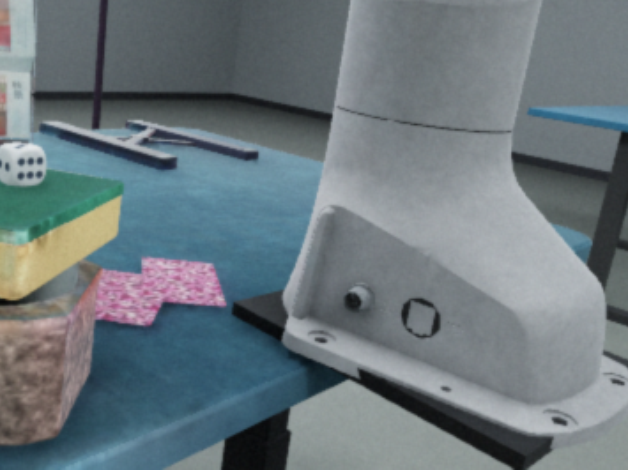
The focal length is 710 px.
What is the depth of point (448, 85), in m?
0.39
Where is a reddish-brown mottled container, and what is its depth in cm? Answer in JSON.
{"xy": [43, 363], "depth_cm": 30.3}
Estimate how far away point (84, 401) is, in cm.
35.3
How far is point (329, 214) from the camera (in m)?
0.42
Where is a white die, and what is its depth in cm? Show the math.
Pixel: (32, 158)
Opposite edges: (20, 143), (20, 185)
Size in pixels = 185 - 143 = 42 px
Actual size ≈ 2.0 cm
Depth = focal length × actual size / size in pixels = 710 × 2.0 / 42 = 33.8 cm
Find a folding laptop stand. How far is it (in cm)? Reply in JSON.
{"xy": [154, 158], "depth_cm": 88.6}
